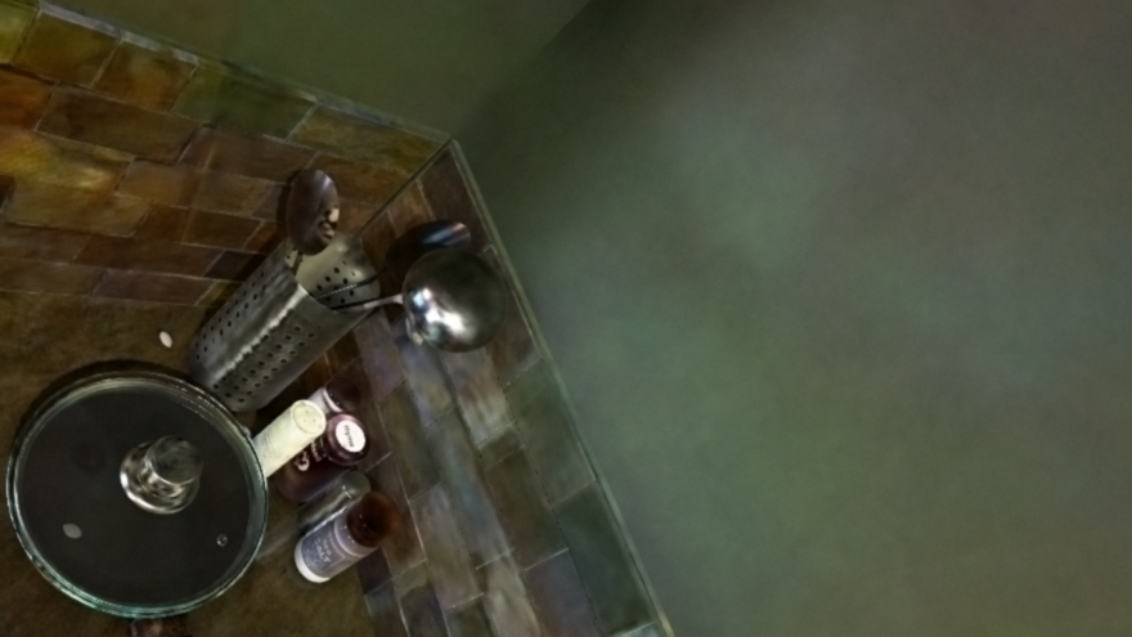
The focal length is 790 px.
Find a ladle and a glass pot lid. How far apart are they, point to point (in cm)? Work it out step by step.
Ladle: at (440, 308), depth ≈ 58.9 cm
Glass pot lid: at (151, 452), depth ≈ 58.2 cm
Gap across the image ≈ 23.8 cm
Depth gap = 58.9 − 58.2 = 0.7 cm
Total distance = √(gap across the image² + depth gap²) = √(23.8² + 0.7²) = 23.8 cm
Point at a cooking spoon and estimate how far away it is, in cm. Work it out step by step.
Location: (317, 232)
Edges: (307, 171), (317, 254)
Size in the image = √((317 − 307)² + (254 − 171)²) = 84 px
Physical size ≈ 7.3 cm
Distance from the camera = focal length × physical size ÷ size in the image = 790 × 7.3 ÷ 84 = 68.7 cm
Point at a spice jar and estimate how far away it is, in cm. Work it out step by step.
Location: (333, 555)
Edges: (318, 526), (345, 568)
Size in the image = √((345 − 318)² + (568 − 526)²) = 50 px
Physical size ≈ 4.4 cm
Distance from the camera = focal length × physical size ÷ size in the image = 790 × 4.4 ÷ 50 = 69.5 cm
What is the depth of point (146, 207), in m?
0.641
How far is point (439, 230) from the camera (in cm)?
67.7
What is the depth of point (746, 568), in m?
0.513
